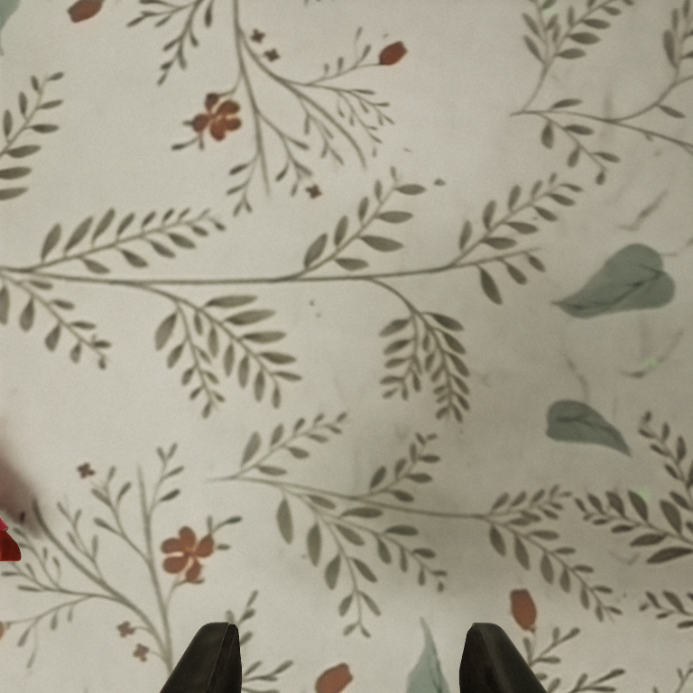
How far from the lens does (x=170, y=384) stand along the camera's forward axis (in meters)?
0.14

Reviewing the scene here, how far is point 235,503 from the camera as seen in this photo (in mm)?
135

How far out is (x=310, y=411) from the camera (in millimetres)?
138

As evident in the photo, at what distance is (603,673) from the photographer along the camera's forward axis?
134mm

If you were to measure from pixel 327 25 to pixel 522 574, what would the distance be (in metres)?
0.15

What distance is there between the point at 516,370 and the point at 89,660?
0.13 metres

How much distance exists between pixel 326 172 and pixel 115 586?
11.9 cm

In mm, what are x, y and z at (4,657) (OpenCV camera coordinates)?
(-83, 76, 130)

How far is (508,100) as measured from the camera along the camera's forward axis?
0.15 m

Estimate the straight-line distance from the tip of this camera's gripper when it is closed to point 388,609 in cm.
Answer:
4.4

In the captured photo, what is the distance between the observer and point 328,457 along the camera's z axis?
0.449 ft

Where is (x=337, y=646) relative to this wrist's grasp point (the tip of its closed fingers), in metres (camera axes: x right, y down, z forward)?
(-0.003, 0.021, 0.040)

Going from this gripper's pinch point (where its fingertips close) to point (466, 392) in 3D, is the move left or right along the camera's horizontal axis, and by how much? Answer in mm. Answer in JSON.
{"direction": "right", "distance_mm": 30}

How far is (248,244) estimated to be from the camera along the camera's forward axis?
0.14 metres

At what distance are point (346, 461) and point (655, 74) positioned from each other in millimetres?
136

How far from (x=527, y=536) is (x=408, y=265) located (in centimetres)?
7.6

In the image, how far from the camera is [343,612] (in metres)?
0.13

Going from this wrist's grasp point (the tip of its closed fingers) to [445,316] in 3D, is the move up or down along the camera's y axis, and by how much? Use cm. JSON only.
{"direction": "up", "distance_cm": 6.1}

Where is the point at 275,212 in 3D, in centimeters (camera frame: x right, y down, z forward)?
(-1.9, -3.6, 14.3)

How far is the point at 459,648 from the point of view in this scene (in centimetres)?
13.3

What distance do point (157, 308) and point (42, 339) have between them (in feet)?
0.10

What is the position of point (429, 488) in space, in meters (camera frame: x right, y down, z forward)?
(0.021, 0.036, 0.137)
